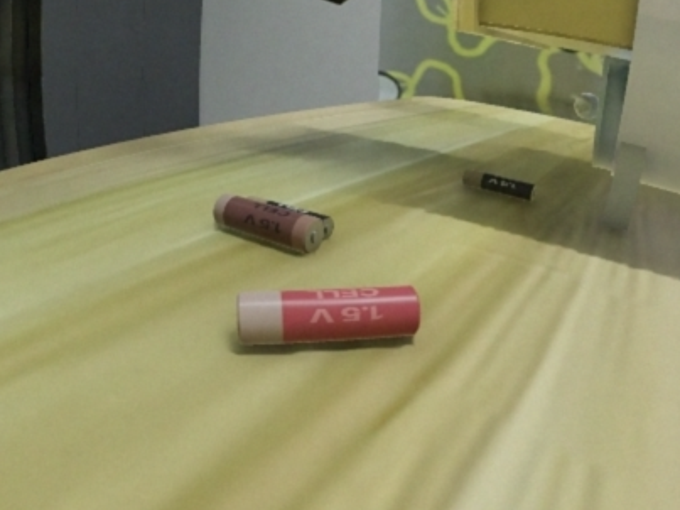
In the comparison between the dark red battery @ (235,217) and the point at (24,458), the closer to the camera is the point at (24,458).
The 3D distance between the point at (63,396) and the dark red battery @ (235,217) comes to 0.109 m.
From the viewpoint of this photo, the point at (63,396) is 0.108 m away.
From the viewpoint of this photo, the point at (32,505) is 0.077 m away.
